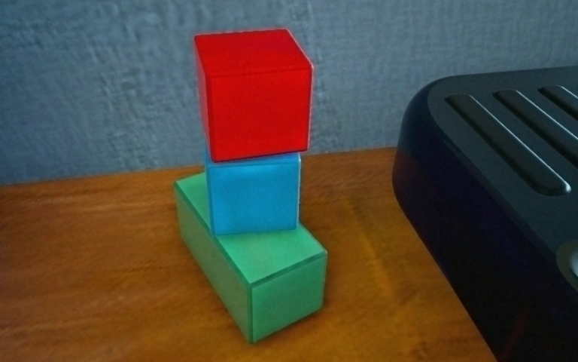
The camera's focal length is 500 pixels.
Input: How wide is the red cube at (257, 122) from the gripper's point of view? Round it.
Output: around 3cm
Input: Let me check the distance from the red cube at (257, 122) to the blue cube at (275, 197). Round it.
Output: around 3cm
